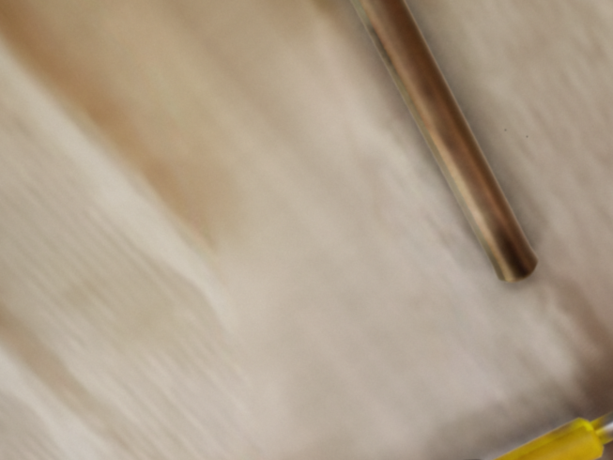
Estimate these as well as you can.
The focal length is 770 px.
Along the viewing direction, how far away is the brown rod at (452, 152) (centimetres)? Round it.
15
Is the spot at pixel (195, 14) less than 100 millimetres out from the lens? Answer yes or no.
No.
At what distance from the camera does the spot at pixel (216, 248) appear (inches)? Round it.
7
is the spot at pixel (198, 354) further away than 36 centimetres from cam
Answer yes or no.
No.
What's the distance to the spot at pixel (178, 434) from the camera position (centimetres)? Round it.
18
